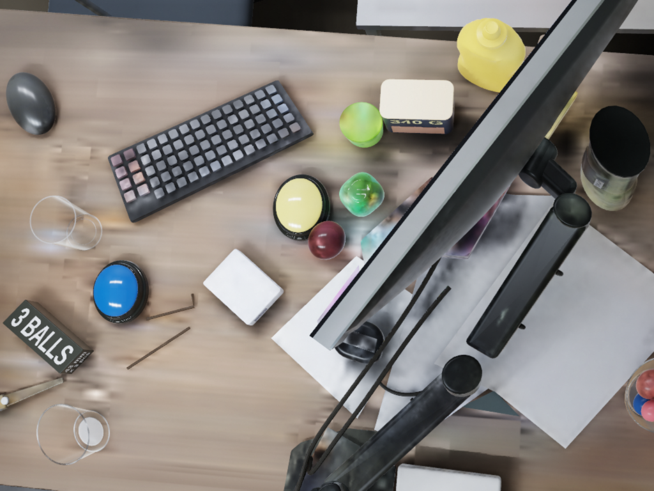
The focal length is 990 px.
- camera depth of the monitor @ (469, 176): 3 feet
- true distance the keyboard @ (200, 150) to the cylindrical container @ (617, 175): 2 feet
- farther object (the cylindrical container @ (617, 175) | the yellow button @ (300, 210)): the yellow button
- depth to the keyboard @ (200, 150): 5 feet
